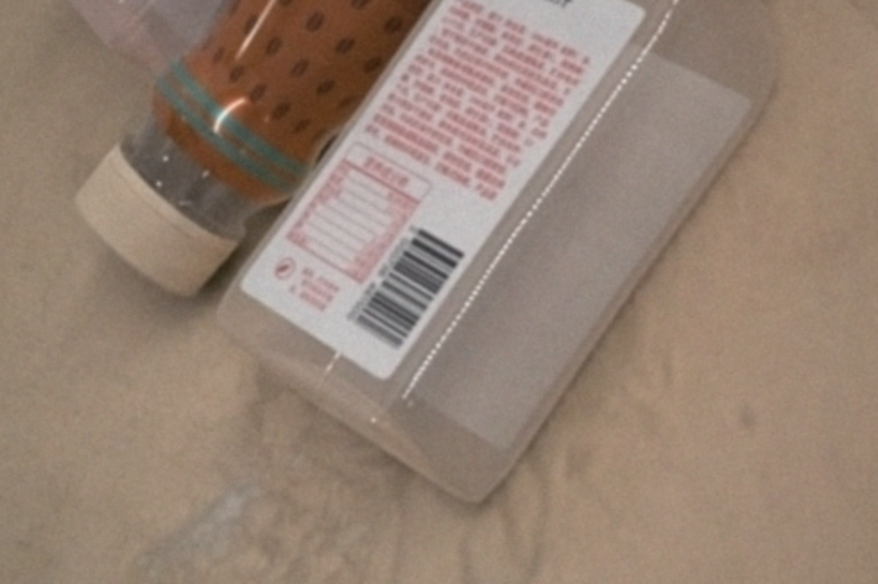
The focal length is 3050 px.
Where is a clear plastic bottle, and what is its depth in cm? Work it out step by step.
Position in the image: (409, 260)
Endpoints: (399, 46), (670, 236)
Apparent size = sqrt((670 - 399)**2 + (236 - 46)**2) = 331 px
True size ~ 7.1 cm
Distance from the camera = focal length * true size / apparent size = 3050 * 7.1 / 331 = 65.4 cm
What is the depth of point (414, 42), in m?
0.645
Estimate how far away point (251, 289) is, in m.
0.638
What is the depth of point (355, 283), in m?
0.622
